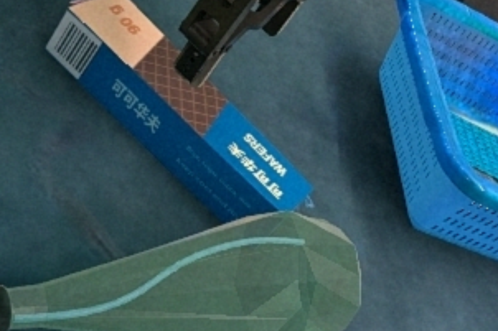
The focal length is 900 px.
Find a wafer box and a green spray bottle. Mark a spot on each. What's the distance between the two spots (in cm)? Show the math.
Wafer box: pixel (208, 140), depth ≈ 60.0 cm
Green spray bottle: pixel (249, 272), depth ≈ 50.0 cm
Difference in the image plane ≈ 7.6 cm
Depth difference = 60.0 - 50.0 = 10.0 cm
Straight-line distance = √(difference in the image plane² + depth difference²) = √(7.6² + 10.0²) = 12.6 cm
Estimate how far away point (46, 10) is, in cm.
66.0
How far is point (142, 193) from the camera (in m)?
0.59
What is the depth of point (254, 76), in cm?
76.1
